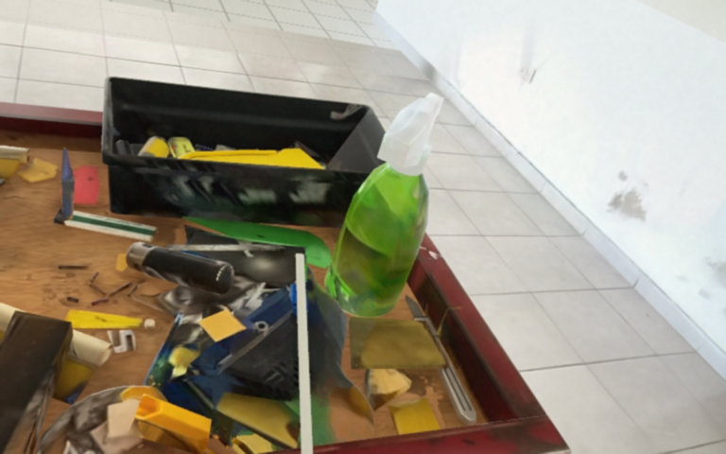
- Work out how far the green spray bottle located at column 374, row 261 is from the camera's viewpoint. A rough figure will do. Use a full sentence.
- The green spray bottle located at column 374, row 261 is at a depth of 54 cm.
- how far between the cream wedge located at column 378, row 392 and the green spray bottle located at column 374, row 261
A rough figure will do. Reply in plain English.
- Straight-line distance, the cream wedge located at column 378, row 392 to the green spray bottle located at column 374, row 261: 11 cm.
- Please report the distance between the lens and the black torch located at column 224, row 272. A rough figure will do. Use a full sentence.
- The black torch located at column 224, row 272 is at a depth of 51 cm.
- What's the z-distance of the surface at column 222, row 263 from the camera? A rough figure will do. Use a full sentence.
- The surface at column 222, row 263 lies at roughly 51 cm from the camera.
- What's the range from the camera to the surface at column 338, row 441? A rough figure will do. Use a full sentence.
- The surface at column 338, row 441 has a depth from the camera of 44 cm.
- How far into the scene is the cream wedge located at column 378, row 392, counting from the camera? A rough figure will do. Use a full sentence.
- Measured from the camera, the cream wedge located at column 378, row 392 is 50 cm away.
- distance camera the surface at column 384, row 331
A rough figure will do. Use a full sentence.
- The estimated depth of the surface at column 384, row 331 from the camera is 55 cm.
